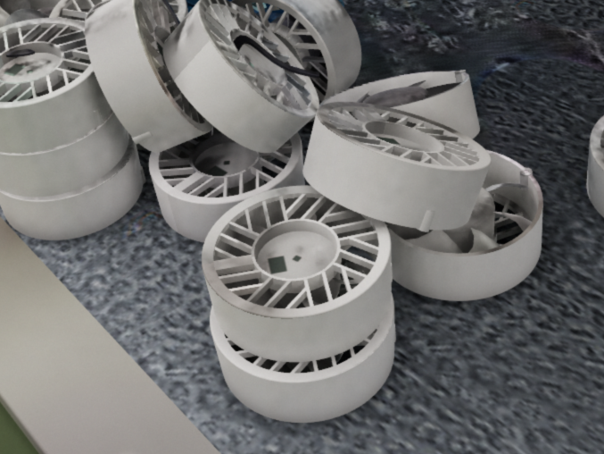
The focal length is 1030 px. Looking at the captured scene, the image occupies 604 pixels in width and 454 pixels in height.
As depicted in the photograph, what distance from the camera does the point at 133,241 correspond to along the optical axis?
0.502 meters

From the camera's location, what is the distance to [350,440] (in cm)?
40.3

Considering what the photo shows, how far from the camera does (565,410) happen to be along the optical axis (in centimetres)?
40.4

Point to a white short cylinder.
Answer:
(349, 152)

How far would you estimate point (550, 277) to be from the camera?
1.501ft

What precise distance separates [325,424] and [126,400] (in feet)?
0.275

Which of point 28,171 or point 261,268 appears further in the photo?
point 28,171

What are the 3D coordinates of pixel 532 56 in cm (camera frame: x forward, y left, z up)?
(58.4, -12.9, 9.6)

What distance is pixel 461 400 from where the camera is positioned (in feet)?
1.353

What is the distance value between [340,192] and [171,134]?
103mm

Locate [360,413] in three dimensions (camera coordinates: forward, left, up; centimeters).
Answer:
(41.2, -2.4, -7.4)

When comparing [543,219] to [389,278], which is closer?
[389,278]

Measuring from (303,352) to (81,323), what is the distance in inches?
4.71

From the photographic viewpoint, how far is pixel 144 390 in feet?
1.405

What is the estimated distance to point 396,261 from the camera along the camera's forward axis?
0.454m

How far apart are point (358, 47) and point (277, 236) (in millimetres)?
149

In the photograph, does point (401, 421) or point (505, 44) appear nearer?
point (401, 421)

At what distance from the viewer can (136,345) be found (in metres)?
0.451
